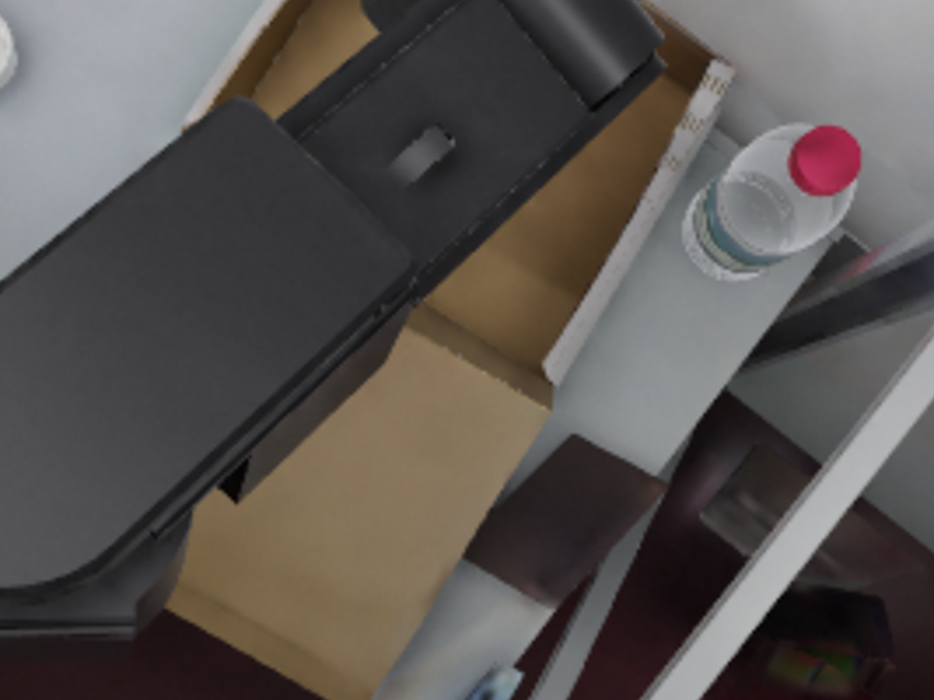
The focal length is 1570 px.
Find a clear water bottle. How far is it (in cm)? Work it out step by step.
Pixel: (736, 218)
Edges: (730, 164), (799, 251)
Apparent span = sqrt((799 - 730)^2 + (251 - 164)^2) = 111 px
Actual span: about 5.8 cm
Depth = focal length * actual span / apparent span = 1570 * 5.8 / 111 = 82.0 cm
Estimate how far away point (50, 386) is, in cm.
44.3
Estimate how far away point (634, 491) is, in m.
0.944
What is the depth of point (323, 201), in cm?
48.2
